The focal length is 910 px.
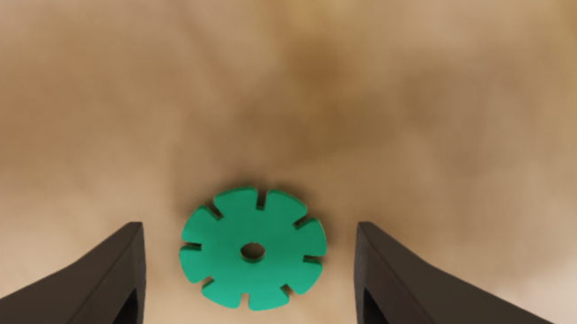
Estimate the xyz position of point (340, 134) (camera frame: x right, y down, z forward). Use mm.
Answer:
(11, -6, 192)

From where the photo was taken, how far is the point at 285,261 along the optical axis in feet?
0.670

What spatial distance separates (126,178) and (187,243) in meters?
0.021

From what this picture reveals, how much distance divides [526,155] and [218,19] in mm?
72

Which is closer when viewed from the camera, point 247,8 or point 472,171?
point 247,8

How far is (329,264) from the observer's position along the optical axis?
0.208 meters

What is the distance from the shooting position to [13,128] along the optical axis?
0.188m

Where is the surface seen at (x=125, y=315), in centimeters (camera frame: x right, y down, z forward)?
(-3.1, 2.9, 17.0)

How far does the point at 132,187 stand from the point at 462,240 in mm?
75

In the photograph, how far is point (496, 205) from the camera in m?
0.202

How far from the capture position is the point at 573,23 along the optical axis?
182 millimetres

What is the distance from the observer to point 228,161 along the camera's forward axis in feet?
0.636

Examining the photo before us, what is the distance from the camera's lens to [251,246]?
0.673ft

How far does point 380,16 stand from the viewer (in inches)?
7.06

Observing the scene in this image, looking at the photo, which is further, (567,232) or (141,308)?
(567,232)

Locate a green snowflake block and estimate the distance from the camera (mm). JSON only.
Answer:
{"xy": [240, 201], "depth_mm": 196}

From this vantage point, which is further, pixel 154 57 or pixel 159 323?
pixel 159 323

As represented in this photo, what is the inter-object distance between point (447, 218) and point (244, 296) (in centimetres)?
5.0
